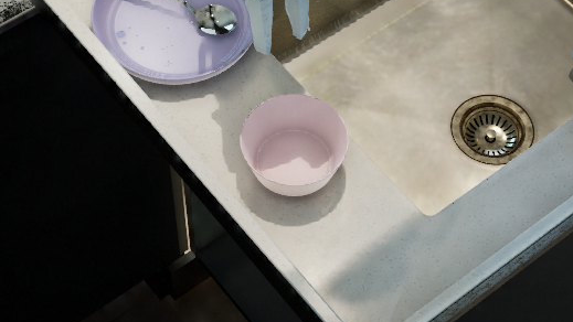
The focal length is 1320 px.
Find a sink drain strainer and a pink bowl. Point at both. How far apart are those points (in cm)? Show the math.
Sink drain strainer: pixel (501, 127), depth ≈ 177.8 cm
Pink bowl: pixel (277, 147), depth ≈ 147.5 cm
Difference in the image plane ≈ 29.2 cm
Depth difference = 177.8 − 147.5 = 30.3 cm
Straight-line distance = √(difference in the image plane² + depth difference²) = √(29.2² + 30.3²) = 42.1 cm
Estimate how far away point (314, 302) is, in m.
1.322
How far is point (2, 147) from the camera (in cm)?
168.9
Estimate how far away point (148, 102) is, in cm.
145.6
